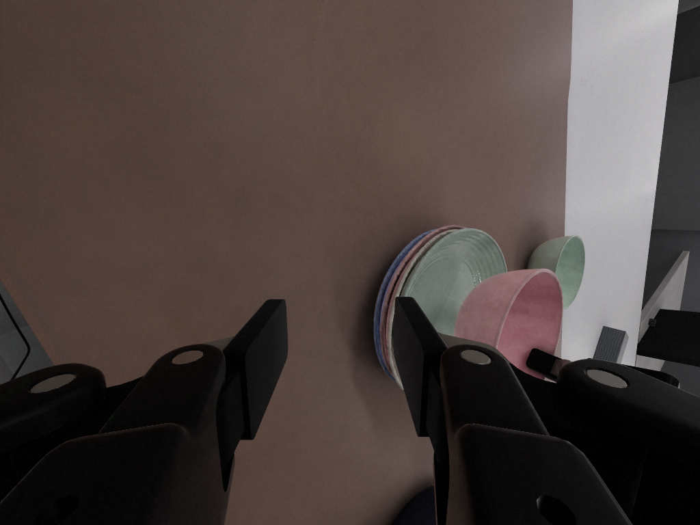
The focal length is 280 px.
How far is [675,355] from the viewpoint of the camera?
1.193m

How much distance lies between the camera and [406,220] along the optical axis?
334mm

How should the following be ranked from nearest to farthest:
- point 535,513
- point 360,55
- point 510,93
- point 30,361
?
point 535,513 → point 360,55 → point 510,93 → point 30,361

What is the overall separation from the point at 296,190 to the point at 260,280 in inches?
3.41

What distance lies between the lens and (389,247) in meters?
0.325

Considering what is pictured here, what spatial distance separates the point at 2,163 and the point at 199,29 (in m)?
0.146

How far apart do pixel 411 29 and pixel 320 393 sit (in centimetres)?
40.2

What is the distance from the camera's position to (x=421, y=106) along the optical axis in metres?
0.322

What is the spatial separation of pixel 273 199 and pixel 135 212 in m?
0.097

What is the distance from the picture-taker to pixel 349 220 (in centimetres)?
28.9

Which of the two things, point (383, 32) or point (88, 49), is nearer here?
point (88, 49)

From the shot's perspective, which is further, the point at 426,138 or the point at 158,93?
the point at 426,138

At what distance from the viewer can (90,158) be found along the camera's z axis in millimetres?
174

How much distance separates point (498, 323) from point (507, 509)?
0.733 feet

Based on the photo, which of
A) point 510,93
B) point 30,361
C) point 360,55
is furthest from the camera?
point 30,361

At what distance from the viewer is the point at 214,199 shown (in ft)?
0.709

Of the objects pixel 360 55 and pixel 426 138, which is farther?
pixel 426 138

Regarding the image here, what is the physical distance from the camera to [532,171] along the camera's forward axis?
0.489 m

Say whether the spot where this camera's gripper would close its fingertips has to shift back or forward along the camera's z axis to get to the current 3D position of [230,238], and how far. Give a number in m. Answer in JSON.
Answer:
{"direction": "forward", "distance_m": 0.129}

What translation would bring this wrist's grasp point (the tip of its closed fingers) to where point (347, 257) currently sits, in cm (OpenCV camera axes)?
(0.1, -2.7, 19.6)

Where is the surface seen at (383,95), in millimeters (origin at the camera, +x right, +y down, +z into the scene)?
(35, -174, 291)

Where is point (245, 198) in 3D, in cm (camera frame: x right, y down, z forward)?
(-8.6, -5.2, 22.9)

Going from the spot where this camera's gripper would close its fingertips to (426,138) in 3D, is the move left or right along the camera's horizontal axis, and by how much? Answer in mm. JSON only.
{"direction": "right", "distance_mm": 95}

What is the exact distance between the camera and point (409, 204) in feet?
1.094

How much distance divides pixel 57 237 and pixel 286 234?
0.147 meters

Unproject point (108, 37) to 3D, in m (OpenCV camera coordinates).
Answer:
(-0.148, -0.138, 0.172)

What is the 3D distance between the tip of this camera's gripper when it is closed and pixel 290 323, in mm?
182
